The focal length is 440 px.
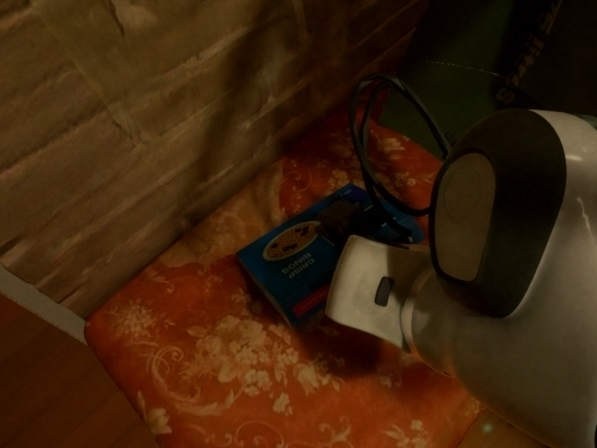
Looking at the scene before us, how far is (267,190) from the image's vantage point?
66.4 centimetres

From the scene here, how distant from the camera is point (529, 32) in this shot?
0.547m

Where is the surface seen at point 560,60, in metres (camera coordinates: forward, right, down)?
(0.512, 0.307, -0.192)

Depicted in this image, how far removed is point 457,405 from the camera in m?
0.501

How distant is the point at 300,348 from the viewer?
1.760 feet

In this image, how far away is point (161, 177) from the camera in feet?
1.809

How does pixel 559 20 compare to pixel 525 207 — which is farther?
pixel 559 20

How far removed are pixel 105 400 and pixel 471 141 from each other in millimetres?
962

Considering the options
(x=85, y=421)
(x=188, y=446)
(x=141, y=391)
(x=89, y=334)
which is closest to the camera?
(x=188, y=446)

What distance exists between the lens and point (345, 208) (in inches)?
16.56

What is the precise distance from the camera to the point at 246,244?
617 millimetres

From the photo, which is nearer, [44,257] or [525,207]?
[525,207]

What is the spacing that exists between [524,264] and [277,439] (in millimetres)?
373

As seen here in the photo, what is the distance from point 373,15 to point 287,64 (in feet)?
0.618

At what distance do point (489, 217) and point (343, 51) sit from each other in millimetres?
538

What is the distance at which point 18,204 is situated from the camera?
42.9cm

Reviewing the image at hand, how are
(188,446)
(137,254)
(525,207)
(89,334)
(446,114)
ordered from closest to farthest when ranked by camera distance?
(525,207), (188,446), (89,334), (137,254), (446,114)

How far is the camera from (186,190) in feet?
1.975

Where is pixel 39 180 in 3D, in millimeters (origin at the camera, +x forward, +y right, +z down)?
(431, -256, -43)

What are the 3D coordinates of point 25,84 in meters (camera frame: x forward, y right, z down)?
(0.370, -0.232, -0.118)

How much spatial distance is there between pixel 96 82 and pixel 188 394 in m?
0.354

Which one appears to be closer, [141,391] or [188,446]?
[188,446]

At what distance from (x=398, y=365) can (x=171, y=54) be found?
433 mm
